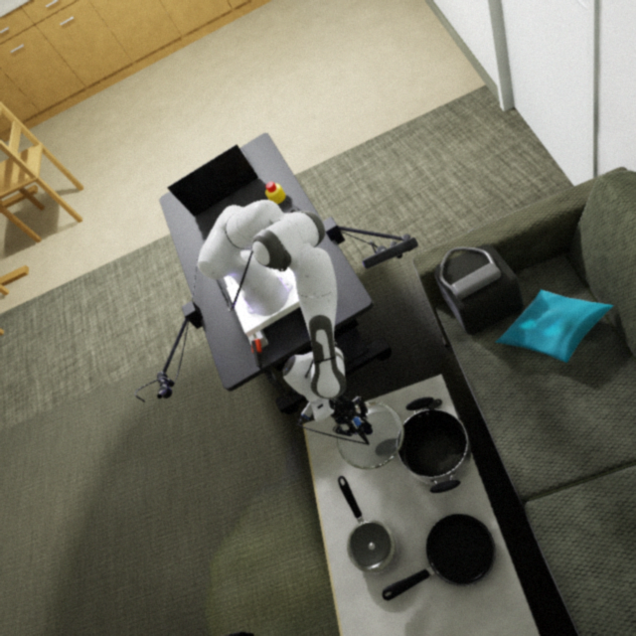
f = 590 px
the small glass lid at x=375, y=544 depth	6 feet
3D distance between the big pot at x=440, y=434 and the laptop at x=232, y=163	5 feet
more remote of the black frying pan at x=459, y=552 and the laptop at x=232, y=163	The laptop
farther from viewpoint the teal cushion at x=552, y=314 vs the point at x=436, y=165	The point at x=436, y=165
